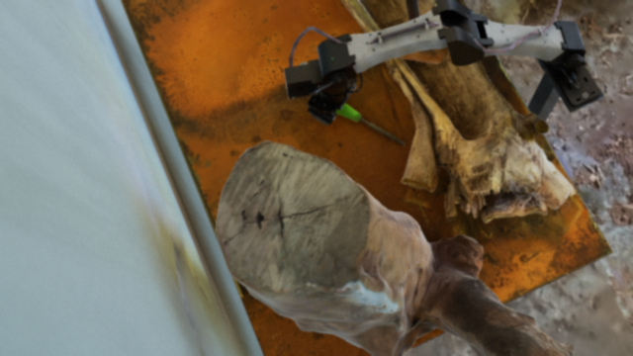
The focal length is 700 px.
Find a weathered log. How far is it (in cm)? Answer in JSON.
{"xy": [469, 116], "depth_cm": 152.6}
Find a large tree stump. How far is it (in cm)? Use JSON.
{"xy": [287, 207], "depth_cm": 117.6}
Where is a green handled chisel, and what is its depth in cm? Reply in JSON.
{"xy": [353, 115], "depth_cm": 156.5}
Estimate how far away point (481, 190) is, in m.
1.36
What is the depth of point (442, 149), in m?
1.43
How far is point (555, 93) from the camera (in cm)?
166.7
